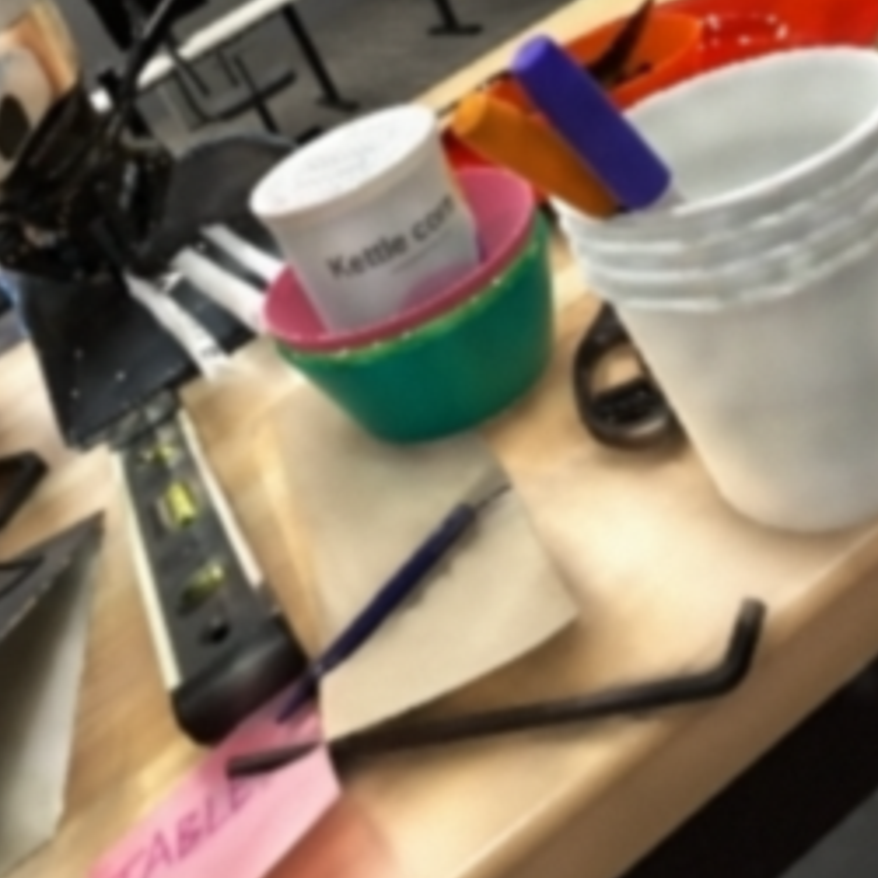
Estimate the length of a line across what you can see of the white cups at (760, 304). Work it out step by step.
True size ≈ 12.6 cm
Endpoints: (716, 70), (804, 530)
Size in the image = √((804 - 716)² + (530 - 70)²) = 468 px
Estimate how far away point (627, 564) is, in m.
0.248
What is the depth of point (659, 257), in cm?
18.2
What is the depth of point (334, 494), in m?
0.337
